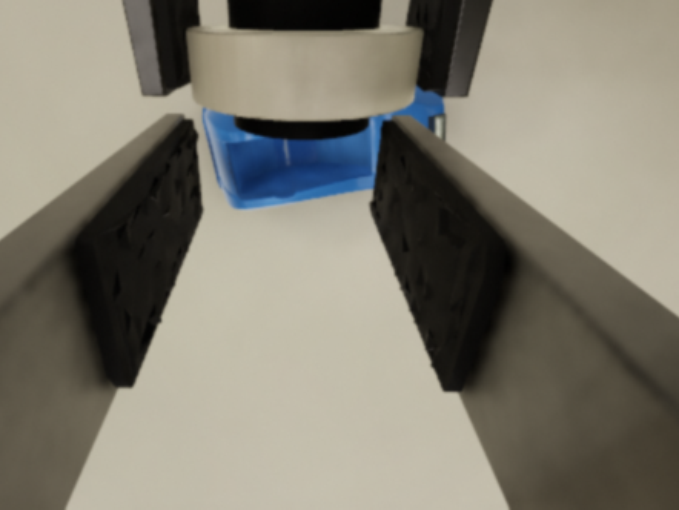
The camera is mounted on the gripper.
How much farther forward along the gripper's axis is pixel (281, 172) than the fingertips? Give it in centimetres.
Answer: Approximately 9.4 centimetres.
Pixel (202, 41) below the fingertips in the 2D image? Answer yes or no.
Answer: No.
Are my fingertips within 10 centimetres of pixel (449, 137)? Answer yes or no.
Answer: no
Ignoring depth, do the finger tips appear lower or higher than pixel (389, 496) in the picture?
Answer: The finger tips are higher in the picture.
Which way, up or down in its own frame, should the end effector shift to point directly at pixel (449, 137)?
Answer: Go down.
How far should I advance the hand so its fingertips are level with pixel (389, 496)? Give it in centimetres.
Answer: 10.8 centimetres forward.
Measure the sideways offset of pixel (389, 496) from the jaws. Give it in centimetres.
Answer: Close to 8.9 centimetres right.
